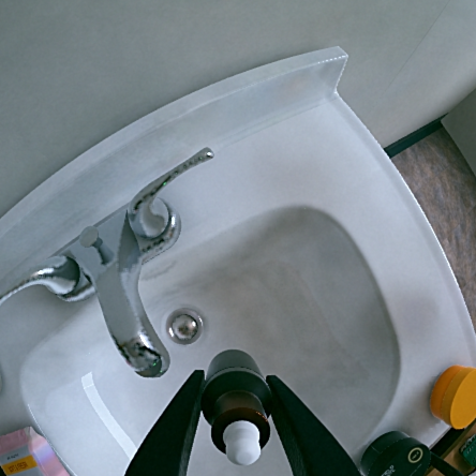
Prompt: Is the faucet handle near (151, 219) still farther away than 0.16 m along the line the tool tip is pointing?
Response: no

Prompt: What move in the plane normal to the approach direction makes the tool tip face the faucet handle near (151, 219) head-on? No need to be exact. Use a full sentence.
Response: For the TCP to aim directly at the faucet handle near (151, 219), the required in-plane correction is 0.06 m left and 0.08 m up.

